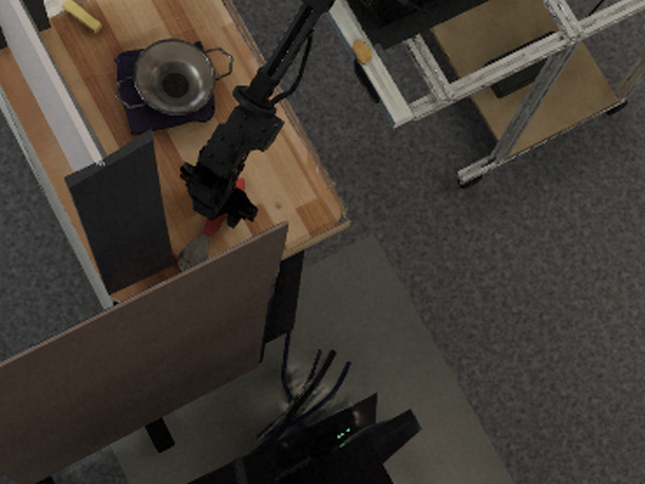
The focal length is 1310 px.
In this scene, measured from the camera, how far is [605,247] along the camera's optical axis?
223.9cm

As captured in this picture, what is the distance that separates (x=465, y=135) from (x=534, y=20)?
22.9cm

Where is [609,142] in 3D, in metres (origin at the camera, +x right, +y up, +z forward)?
(0.504, 0.175, 2.291)

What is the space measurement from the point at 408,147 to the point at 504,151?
0.20 meters

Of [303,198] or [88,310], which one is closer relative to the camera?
[303,198]

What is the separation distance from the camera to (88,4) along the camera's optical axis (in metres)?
1.64

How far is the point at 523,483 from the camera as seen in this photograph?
2.12 metres

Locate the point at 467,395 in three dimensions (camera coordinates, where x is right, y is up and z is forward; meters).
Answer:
(0.238, -0.253, 2.154)

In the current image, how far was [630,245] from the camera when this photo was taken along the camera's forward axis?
7.360 ft

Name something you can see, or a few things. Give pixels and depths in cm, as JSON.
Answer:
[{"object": "silver vessel", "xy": [180, 69], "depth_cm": 161.6}]

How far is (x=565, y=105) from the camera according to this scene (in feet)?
7.24

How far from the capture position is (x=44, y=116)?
1.60m

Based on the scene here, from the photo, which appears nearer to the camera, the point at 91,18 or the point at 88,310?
the point at 91,18

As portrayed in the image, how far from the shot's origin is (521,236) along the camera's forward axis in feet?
7.33

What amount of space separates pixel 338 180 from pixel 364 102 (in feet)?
0.50

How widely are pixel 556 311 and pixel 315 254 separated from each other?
1.371 ft

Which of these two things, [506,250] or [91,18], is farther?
[506,250]

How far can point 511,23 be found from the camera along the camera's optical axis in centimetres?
224.1
